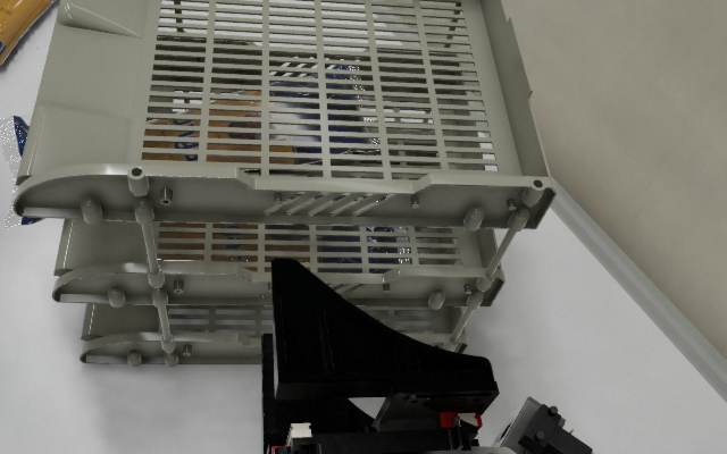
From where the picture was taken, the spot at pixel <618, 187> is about 736 millimetres away.
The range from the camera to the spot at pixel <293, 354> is 344 millimetres.
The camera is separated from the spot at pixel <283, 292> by 365 millimetres.
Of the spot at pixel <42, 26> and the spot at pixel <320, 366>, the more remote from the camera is the spot at pixel <42, 26>.
